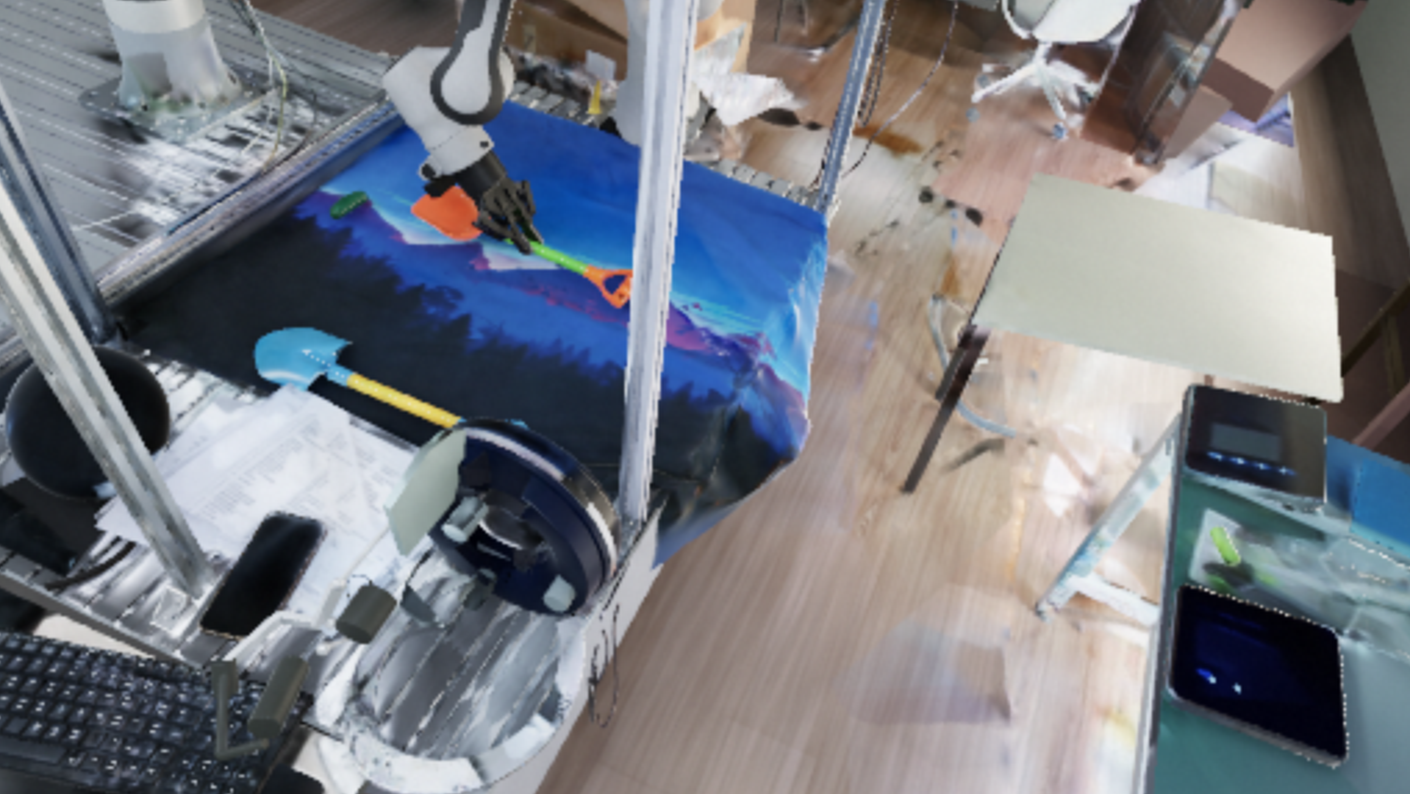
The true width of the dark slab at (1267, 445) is 9.6 inches.
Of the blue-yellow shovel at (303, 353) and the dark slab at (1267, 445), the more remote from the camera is the dark slab.
